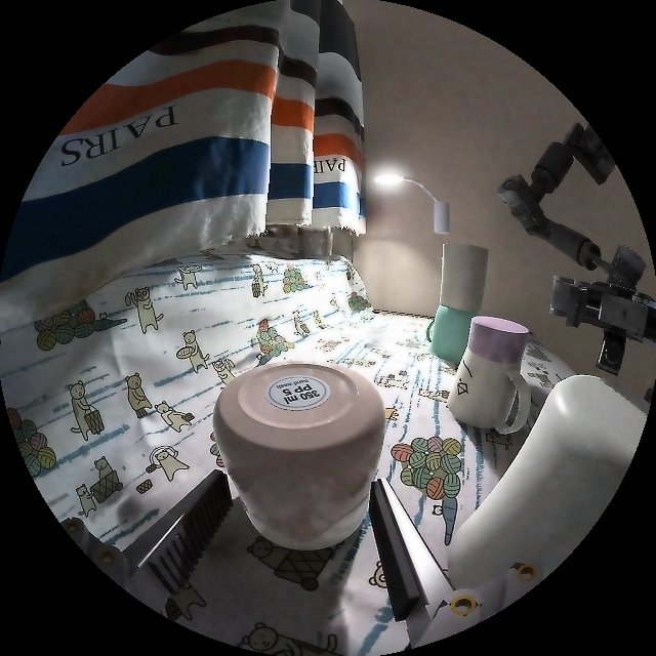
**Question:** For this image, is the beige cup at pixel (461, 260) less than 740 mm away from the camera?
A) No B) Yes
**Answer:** B

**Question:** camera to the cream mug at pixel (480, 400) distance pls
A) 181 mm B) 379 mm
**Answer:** A

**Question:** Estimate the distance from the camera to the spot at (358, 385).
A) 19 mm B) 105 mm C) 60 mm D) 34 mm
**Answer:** B

